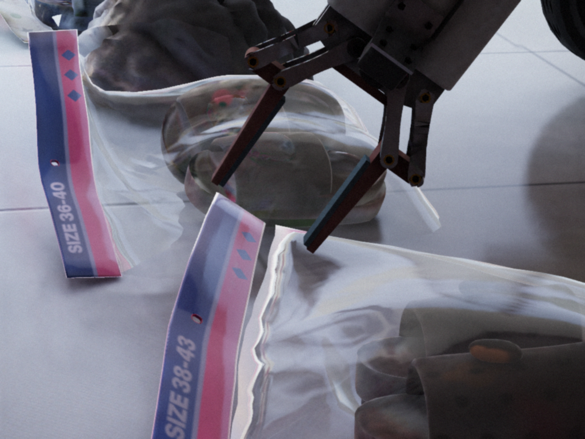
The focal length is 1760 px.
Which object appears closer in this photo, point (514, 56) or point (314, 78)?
point (314, 78)

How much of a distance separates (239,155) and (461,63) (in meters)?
0.132

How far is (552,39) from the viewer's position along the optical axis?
5.902 feet

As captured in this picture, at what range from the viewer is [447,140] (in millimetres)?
1436

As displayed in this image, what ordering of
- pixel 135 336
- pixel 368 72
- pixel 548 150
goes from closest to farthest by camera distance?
1. pixel 368 72
2. pixel 135 336
3. pixel 548 150

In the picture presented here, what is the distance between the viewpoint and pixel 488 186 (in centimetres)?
132.6

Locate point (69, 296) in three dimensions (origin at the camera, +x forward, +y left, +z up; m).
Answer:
(1.083, 0.137, -0.048)

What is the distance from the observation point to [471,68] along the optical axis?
1670mm

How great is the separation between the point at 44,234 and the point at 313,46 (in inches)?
23.75

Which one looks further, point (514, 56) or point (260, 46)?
point (514, 56)

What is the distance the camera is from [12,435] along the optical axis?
901 millimetres

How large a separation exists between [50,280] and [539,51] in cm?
77.8

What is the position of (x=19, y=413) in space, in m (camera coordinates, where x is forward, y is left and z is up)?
(0.925, 0.143, -0.102)

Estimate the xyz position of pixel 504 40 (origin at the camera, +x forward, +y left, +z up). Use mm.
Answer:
(1784, -214, 180)

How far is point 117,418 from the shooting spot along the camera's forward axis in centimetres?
92.4

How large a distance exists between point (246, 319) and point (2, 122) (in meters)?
0.456

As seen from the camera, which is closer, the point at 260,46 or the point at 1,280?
the point at 260,46

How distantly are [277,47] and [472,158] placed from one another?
0.462 metres

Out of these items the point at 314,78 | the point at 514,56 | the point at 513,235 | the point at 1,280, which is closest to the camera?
the point at 1,280

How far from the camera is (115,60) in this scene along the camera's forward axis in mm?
1456

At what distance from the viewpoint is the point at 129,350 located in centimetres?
100.9

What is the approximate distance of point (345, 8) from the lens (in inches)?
37.26

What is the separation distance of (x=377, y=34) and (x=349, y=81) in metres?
0.682
